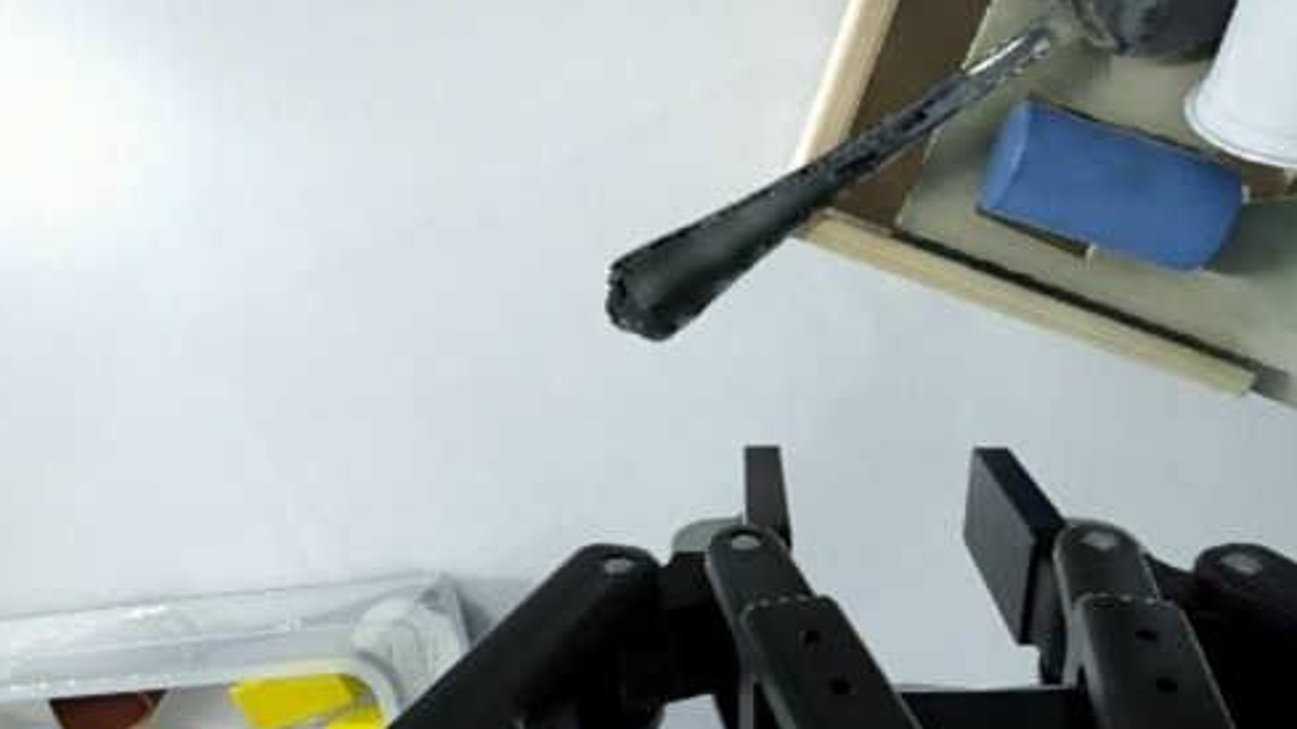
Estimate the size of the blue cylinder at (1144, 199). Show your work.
True size ~ 6.2 cm
Endpoints: (992, 151), (1231, 227)
Size in pixels = sqrt((1231 - 992)**2 + (227 - 151)**2) = 251 px
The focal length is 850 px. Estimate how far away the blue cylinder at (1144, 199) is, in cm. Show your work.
Depth = focal length * true size / size in pixels = 850 * 6.2 / 251 = 21.0 cm
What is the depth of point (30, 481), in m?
0.406
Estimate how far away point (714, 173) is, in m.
0.359
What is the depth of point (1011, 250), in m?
0.240
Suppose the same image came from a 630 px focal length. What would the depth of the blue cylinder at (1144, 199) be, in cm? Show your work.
Depth = focal length * true size / size in pixels = 630 * 6.2 / 251 = 15.6 cm
